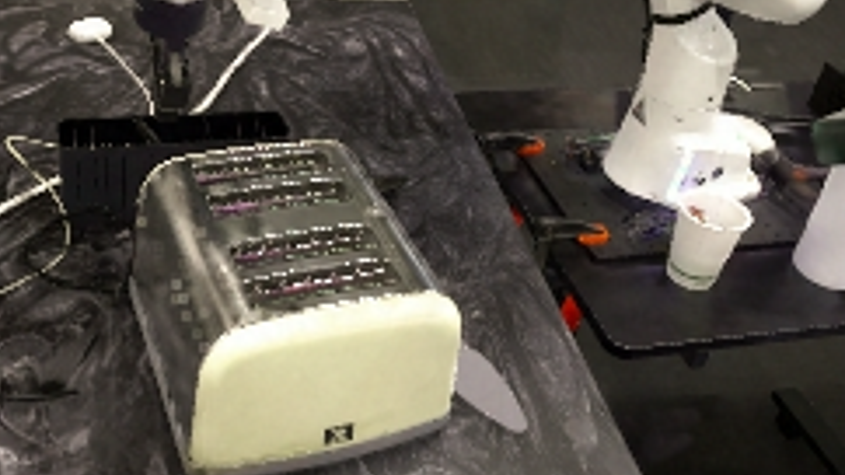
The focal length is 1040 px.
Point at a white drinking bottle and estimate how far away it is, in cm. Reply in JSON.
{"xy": [843, 204], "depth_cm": 133.1}
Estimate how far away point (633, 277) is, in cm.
136.6
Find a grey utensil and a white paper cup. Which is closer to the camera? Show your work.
Grey utensil: pixel (490, 392), depth ≈ 103.7 cm
White paper cup: pixel (700, 270), depth ≈ 133.6 cm
Compare the depths: 103.7 < 133.6
Closer: grey utensil
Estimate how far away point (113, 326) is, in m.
1.064
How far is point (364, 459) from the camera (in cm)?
96.0
